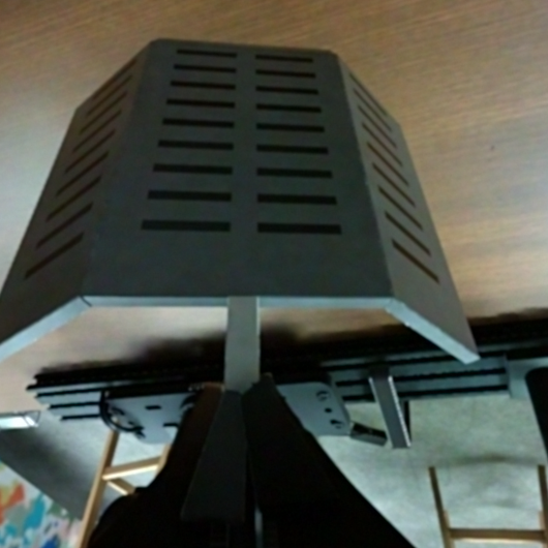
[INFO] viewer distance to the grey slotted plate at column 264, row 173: 4.5 in.
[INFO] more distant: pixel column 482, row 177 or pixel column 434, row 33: Pixel column 482, row 177.
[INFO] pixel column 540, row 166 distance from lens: 9.5 in.
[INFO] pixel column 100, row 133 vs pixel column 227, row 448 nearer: Pixel column 227, row 448.
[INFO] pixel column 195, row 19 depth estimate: 8.8 in.
